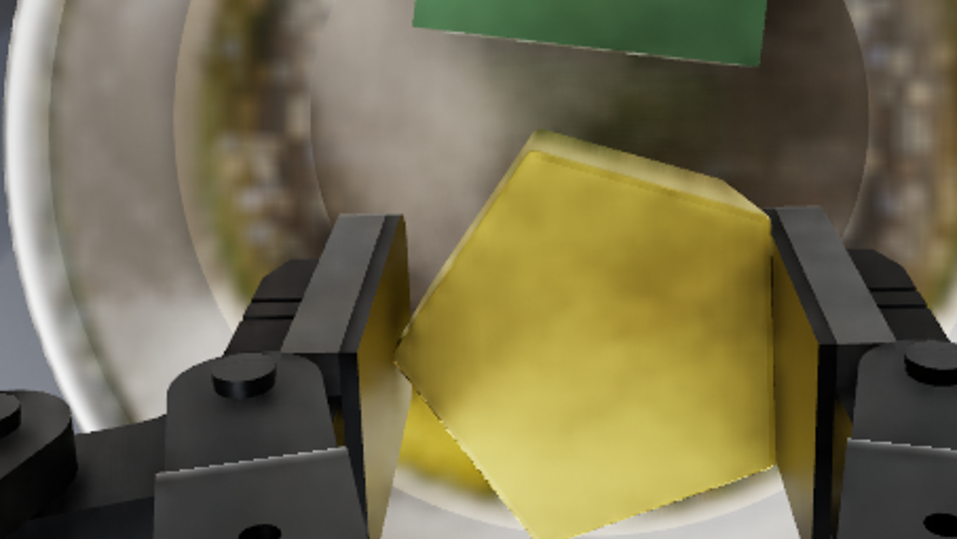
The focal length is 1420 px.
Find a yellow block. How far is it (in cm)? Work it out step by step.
Location: (579, 366)
Endpoints: (510, 511), (729, 186)
Apparent size = √((729 − 510)² + (511 − 186)²) = 392 px
Real size ≈ 4.1 cm
Distance from the camera = focal length × real size ÷ apparent size = 1420 × 4.1 ÷ 392 = 14.9 cm
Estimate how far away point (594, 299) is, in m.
0.143
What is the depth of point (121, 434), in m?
0.115
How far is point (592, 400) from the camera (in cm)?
14.3
